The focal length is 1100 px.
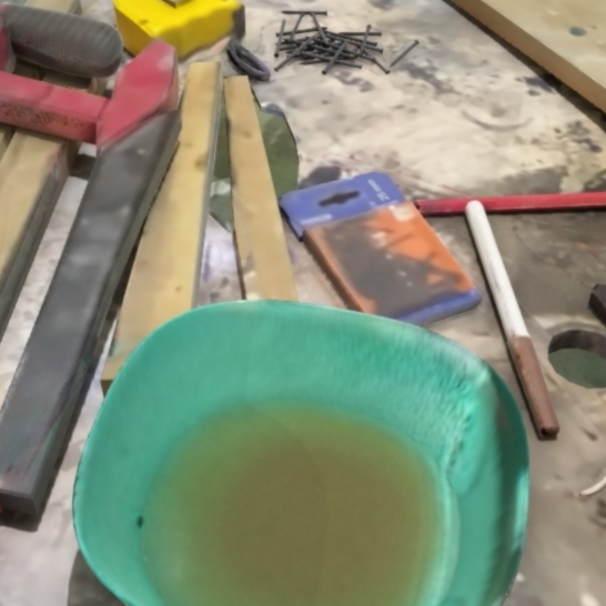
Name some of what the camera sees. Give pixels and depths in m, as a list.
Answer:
- stained bench [588,344]: 0.567 m
- green bowl [410,483]: 0.467 m

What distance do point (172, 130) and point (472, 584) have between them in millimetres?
295

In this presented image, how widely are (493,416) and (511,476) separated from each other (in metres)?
0.031

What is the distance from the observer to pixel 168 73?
614 millimetres

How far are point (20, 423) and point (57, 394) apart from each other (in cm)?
2.0

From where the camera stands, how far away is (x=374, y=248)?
582mm

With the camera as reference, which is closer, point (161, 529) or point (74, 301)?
point (161, 529)

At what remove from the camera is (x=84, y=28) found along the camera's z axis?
0.634 meters

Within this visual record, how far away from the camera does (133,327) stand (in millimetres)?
515

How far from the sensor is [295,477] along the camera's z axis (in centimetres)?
46.5

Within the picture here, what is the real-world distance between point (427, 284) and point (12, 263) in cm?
20.9

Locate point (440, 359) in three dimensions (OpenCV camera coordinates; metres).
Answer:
(0.059, 0.024, 0.473)

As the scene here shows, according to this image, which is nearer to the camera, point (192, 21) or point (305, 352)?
point (305, 352)

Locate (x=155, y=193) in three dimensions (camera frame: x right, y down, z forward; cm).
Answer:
(-7.8, -5.7, 58.4)

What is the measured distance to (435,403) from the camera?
47.8cm

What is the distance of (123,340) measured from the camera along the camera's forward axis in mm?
509

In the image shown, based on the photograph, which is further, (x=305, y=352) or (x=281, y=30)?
(x=281, y=30)

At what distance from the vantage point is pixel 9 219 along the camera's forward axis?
56.9 centimetres
